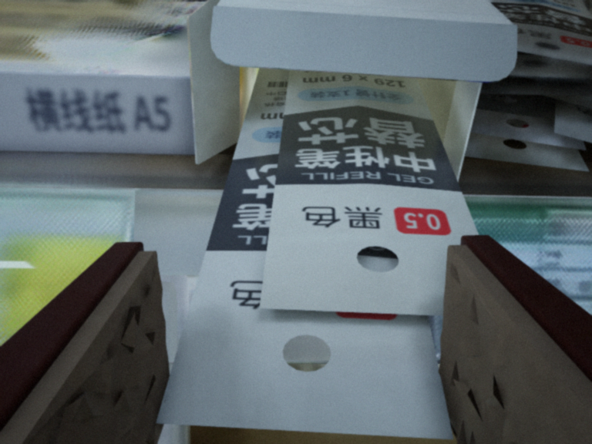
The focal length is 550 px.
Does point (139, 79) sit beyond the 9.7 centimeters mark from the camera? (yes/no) yes
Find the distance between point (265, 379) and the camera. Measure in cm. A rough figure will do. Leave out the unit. 7
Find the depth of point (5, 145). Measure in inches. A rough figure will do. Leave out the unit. 6
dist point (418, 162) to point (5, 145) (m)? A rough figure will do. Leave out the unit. 0.10
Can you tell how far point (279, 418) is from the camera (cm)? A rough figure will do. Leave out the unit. 7
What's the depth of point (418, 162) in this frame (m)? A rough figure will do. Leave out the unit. 0.11
